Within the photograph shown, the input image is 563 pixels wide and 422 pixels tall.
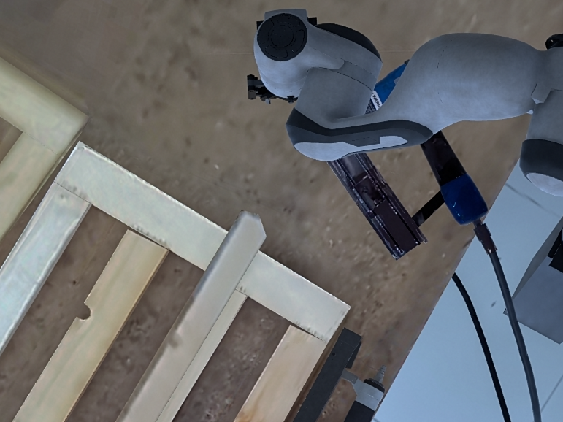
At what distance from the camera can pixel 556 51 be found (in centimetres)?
174.5

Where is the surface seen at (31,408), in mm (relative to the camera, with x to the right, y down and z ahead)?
(-408, 322, 2349)

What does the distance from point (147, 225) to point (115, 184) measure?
0.090 metres

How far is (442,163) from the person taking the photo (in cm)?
235.3

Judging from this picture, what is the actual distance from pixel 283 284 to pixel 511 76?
756 mm

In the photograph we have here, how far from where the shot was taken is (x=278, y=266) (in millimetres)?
2369

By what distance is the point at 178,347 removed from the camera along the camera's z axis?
2342mm

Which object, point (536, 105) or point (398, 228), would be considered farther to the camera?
point (398, 228)

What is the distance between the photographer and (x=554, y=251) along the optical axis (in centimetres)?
237.0

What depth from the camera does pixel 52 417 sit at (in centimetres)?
234.4

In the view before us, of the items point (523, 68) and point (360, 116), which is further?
point (360, 116)

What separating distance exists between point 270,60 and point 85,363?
67.5cm

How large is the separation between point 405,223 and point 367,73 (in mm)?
433

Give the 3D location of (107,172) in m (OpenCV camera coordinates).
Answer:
(-0.291, -0.064, 2.416)

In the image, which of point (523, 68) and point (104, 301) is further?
point (104, 301)

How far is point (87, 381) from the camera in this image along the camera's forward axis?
2.352 m

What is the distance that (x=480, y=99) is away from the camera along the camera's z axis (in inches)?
68.56
